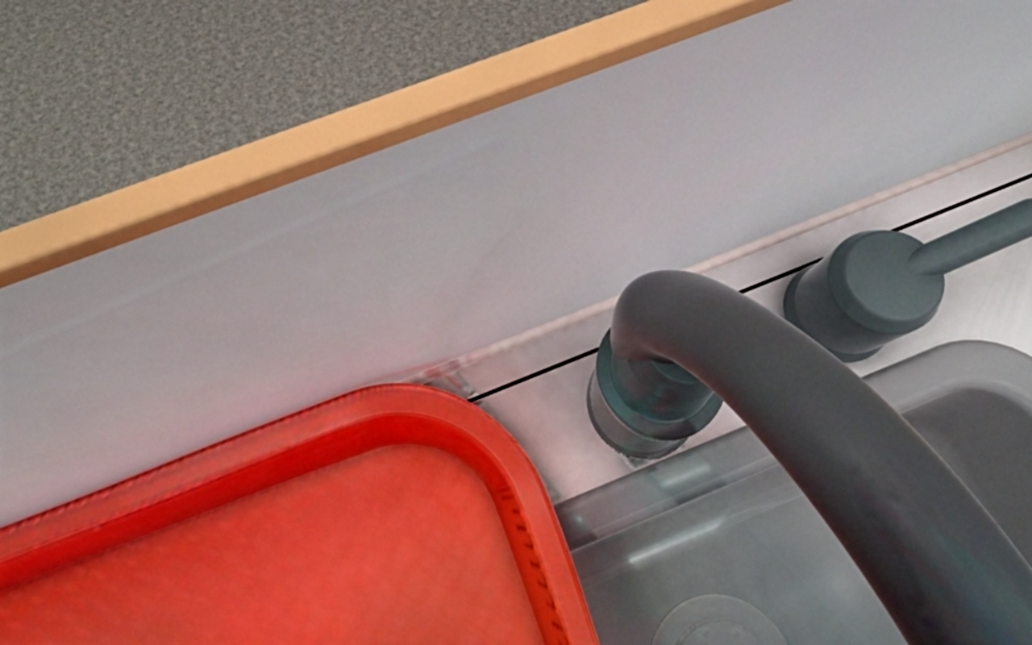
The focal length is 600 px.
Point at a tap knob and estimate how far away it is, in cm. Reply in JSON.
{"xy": [858, 321], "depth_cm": 20.1}
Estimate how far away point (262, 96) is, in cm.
116.4
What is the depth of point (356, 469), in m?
0.222
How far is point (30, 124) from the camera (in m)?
1.164
